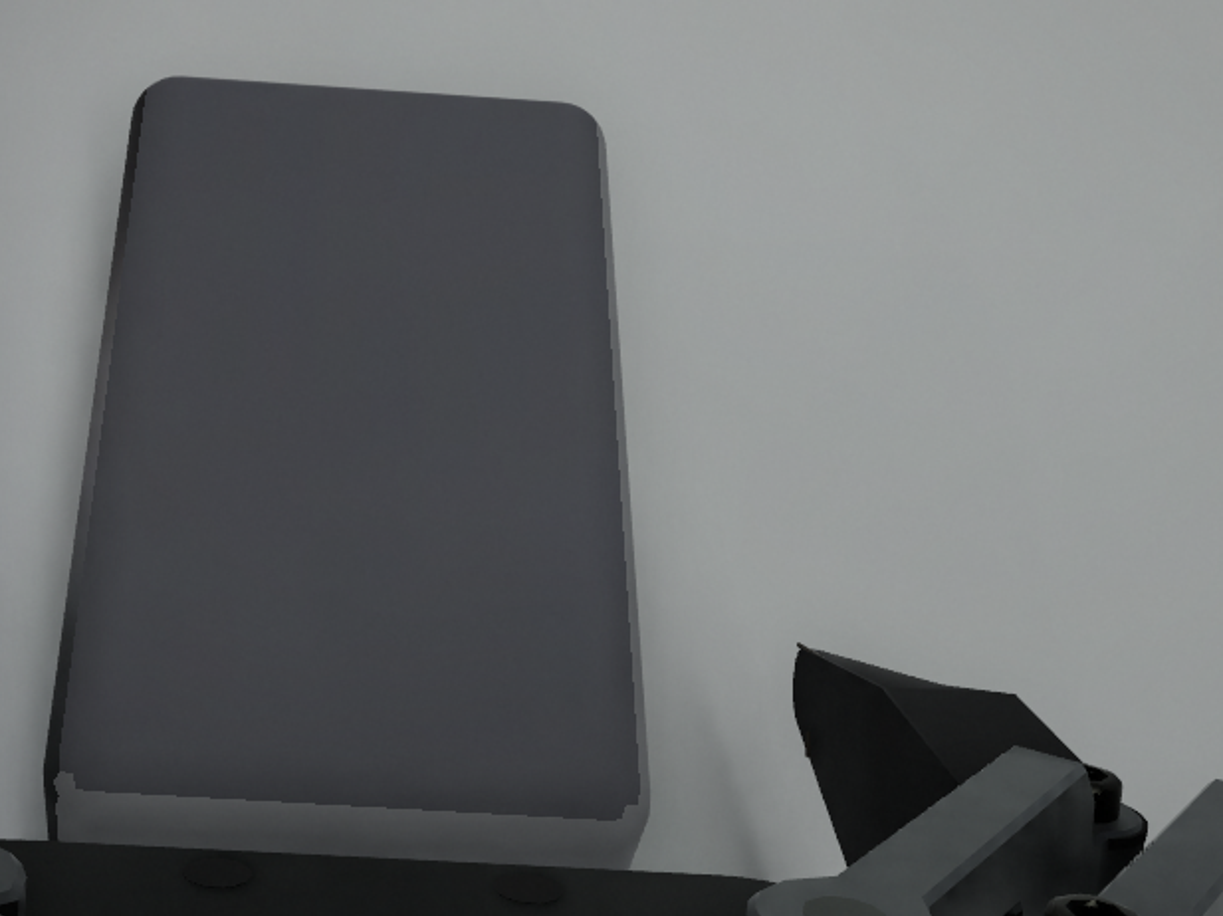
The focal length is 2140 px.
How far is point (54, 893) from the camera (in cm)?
13.2
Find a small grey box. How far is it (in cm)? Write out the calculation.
Pixel: (343, 460)
Opposite edges: (85, 456), (630, 484)
Size in the image = √((630 - 85)² + (484 - 456)²) = 546 px
Physical size ≈ 5.9 cm
Depth = focal length · physical size / size in the image = 2140 · 5.9 / 546 = 23.1 cm
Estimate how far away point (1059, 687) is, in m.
0.26
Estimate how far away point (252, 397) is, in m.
0.23
